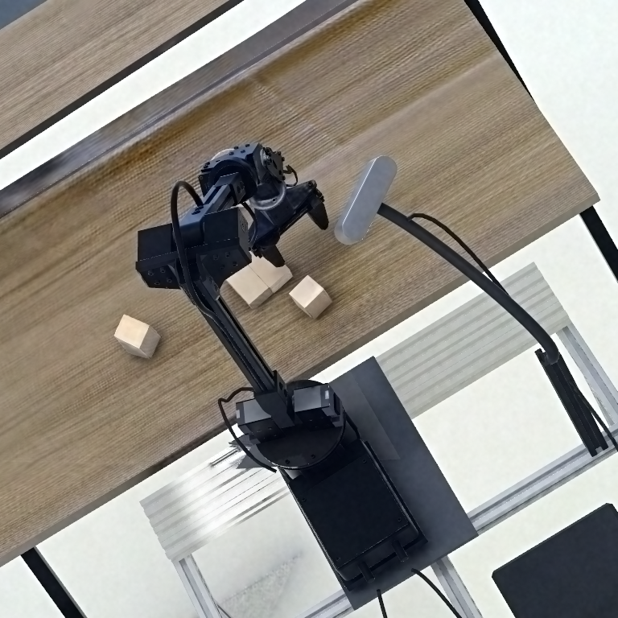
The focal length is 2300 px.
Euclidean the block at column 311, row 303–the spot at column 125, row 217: 0.29 m
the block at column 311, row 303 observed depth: 2.51 m
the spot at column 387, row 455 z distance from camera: 2.41 m
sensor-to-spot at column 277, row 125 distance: 2.67 m
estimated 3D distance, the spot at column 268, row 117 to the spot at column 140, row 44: 0.18 m
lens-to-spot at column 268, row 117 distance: 2.68 m
